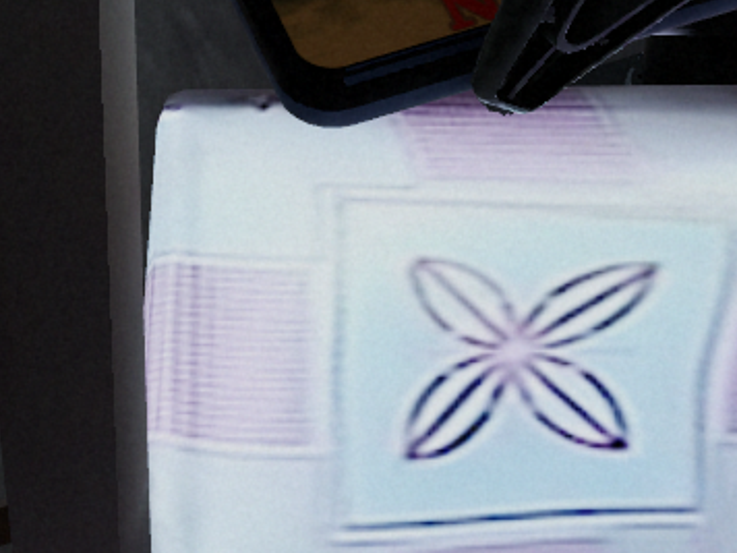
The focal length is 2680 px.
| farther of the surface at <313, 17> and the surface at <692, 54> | surface at <692, 54> |
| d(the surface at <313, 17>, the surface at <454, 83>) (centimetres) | 2 |
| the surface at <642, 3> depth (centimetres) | 39 |
